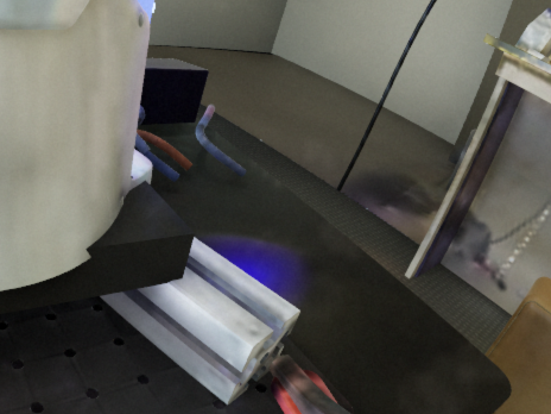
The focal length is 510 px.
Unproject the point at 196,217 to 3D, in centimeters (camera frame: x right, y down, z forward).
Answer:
(-6.0, 0.8, 38.8)

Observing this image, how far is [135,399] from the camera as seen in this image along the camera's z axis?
0.206m

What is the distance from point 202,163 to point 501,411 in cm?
50.7

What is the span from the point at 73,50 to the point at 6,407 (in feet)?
0.464

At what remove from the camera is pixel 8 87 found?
13.3cm

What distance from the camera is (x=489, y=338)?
1.765 meters

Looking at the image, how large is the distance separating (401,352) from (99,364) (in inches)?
7.75

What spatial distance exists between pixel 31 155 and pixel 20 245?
3.1cm

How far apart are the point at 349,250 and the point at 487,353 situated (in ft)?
1.119

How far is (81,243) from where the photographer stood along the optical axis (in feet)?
0.583

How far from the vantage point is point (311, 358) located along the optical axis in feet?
0.952

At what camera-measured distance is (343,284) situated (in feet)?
1.222

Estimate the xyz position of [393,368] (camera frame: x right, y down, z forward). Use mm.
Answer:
(76, 99, 306)

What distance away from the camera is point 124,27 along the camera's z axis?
0.173 meters

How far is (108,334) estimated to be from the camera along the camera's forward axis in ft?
0.768

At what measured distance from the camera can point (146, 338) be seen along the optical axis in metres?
0.241

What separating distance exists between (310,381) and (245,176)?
273 mm

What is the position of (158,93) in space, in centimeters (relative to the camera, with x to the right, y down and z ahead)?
(-11.3, -11.3, 48.9)
